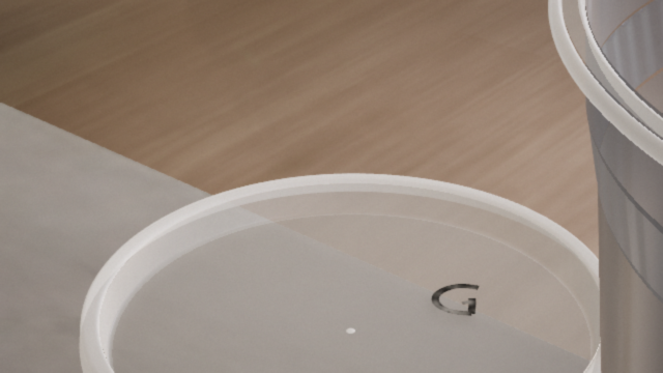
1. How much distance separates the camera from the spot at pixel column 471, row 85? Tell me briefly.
Around 6.2 ft.
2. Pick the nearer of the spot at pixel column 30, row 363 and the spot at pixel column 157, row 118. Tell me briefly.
Going with the spot at pixel column 30, row 363.
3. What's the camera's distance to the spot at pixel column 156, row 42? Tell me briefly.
The camera is 6.5 ft from the spot at pixel column 156, row 42.
